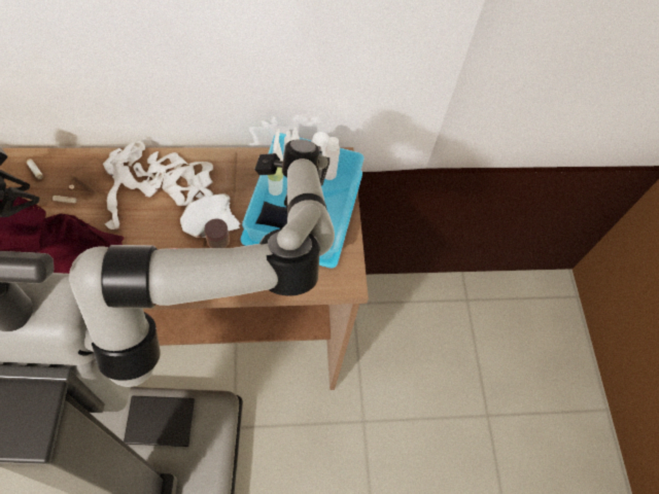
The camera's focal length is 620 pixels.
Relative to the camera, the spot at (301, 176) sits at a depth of 1.04 meters.
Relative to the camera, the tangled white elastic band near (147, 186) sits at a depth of 1.52 meters.
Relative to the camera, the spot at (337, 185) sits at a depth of 1.59 meters.
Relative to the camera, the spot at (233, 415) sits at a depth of 1.98 meters.
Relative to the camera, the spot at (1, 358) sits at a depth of 0.95 meters.
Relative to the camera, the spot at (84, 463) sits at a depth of 1.09 meters.
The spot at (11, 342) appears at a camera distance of 0.89 meters.
